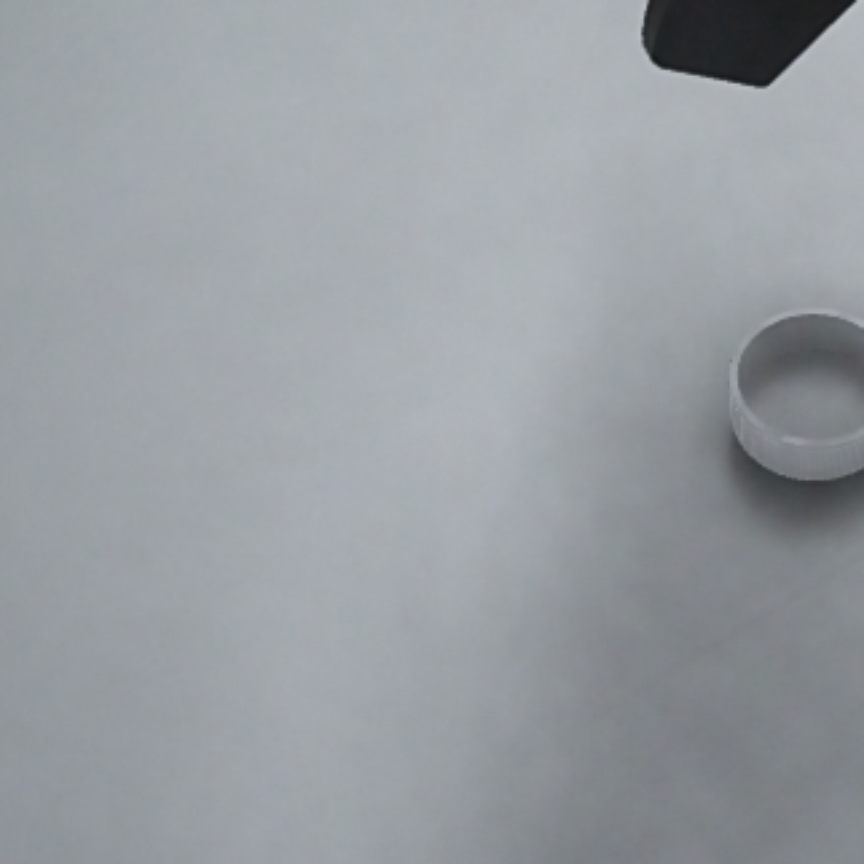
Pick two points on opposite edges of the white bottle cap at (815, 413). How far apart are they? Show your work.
True span ≈ 3.3 cm
Endpoints: (815, 308), (815, 479)
Span in pixels = 479 - 308 = 171 px
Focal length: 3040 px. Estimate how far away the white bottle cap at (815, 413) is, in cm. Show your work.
Distance from the camera = focal length · true span / span in pixels = 3040 · 3.3 / 171 = 58.7 cm
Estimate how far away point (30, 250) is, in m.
0.585
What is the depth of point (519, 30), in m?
0.620
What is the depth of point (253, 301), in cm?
57.8
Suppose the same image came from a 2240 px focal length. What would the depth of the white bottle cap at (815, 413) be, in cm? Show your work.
Distance from the camera = focal length · true span / span in pixels = 2240 · 3.3 / 171 = 43.2 cm
